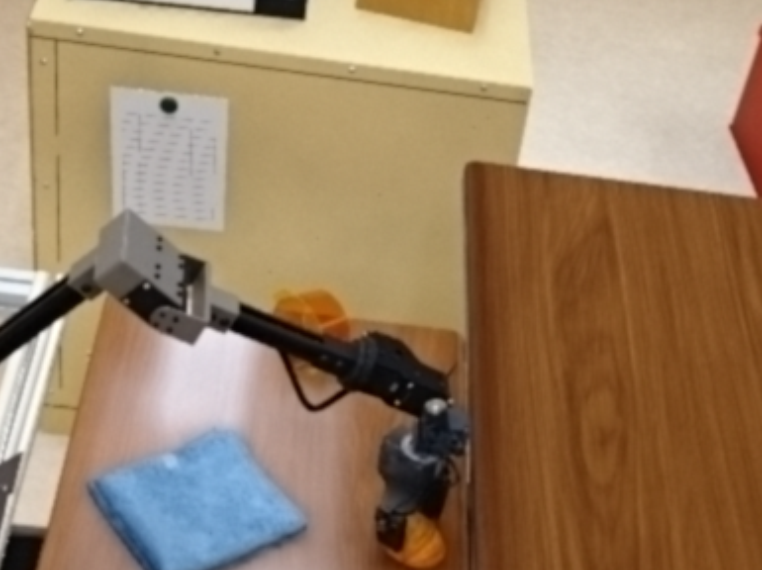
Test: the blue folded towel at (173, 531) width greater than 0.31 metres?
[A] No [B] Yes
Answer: [A] No
